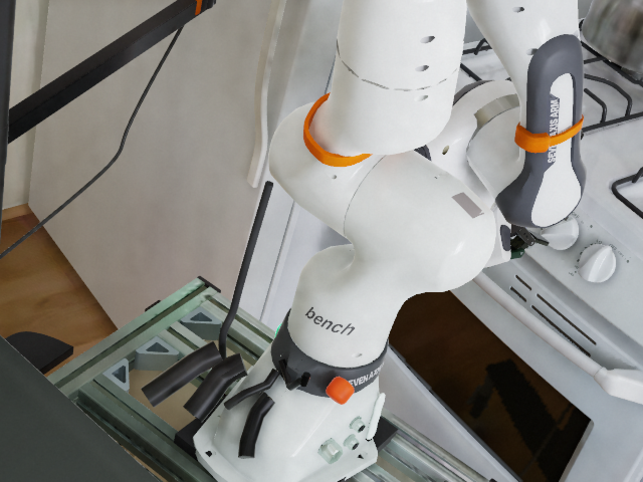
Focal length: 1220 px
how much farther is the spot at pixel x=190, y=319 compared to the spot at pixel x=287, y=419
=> About 0.22 m.
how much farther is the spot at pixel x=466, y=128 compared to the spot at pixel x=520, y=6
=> About 0.19 m.
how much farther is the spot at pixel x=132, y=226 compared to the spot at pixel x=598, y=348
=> About 0.69 m.
